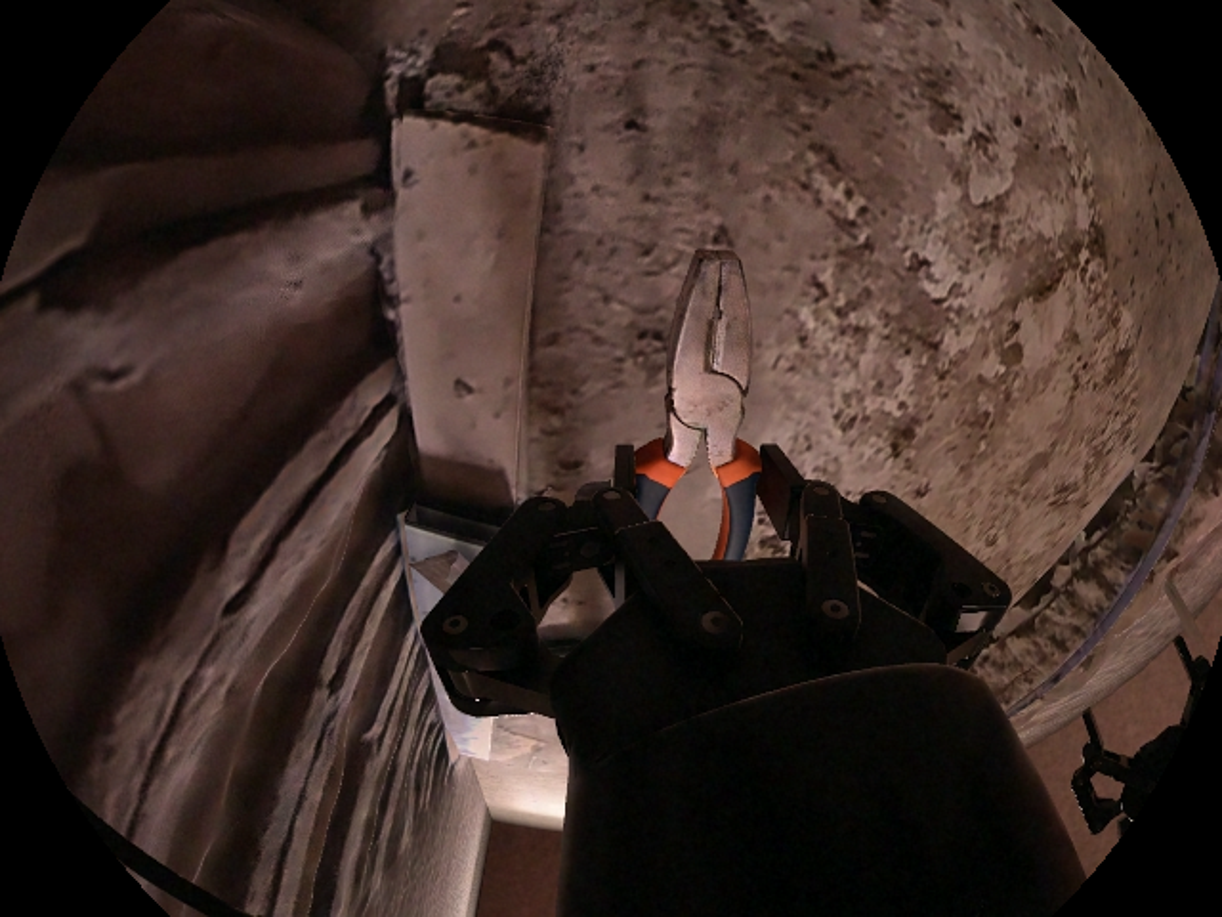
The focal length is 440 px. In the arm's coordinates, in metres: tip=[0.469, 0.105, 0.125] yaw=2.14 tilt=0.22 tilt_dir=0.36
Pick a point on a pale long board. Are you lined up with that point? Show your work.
Pale long board: at (449, 209)
Where the gripper would land: (678, 342)
Gap right in the picture ~ -0.135 m
Gap up in the picture ~ 0.095 m
Picture right, in the arm's axes = (cos(yaw), sin(yaw)) = (cos(2.14), sin(2.14)) = (-0.539, 0.842)
Picture up, in the arm's axes = (-sin(yaw), cos(yaw)) = (-0.842, -0.539)
Move = gap right * picture right + gap up * picture up = -0.135 * (-0.539, 0.842) + 0.095 * (-0.842, -0.539) = (-0.007, -0.165) m
New position = tip + move = (0.469, 0.105) + (-0.007, -0.165) = (0.462, -0.060) m
Length of the move = sqrt((-0.007)**2 + (-0.165)**2) = 0.165 m
Lined up (within 0.02 m)? 0.165 >= 0.02, so no
